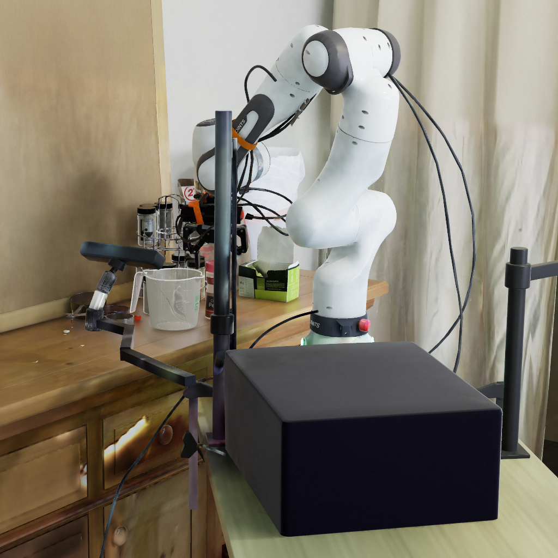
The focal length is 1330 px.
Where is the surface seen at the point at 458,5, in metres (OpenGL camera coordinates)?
(0.503, 0.768, -3.732)

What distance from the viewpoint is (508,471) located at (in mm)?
2379

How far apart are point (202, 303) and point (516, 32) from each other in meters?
1.196

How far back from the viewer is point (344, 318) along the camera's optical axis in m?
2.672

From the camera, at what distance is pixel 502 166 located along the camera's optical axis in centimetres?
370.5

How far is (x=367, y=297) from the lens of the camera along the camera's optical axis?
3405 millimetres

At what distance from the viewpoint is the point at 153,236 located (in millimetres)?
3101

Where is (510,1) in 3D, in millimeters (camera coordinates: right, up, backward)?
(635, 759, -3638)

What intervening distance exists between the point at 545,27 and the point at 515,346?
1468mm

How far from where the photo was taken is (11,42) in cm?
286.1

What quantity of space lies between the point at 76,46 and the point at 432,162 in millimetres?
1205

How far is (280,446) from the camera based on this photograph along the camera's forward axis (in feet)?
6.726

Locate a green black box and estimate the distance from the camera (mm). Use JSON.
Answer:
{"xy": [271, 265], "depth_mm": 3298}

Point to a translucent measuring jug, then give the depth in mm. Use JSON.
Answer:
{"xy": [178, 295], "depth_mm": 2899}

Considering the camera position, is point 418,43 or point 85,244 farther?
point 418,43

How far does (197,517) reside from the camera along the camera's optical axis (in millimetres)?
2989

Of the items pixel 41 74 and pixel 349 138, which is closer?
pixel 349 138

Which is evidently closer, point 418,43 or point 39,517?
point 39,517

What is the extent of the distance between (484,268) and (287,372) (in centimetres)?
165.4
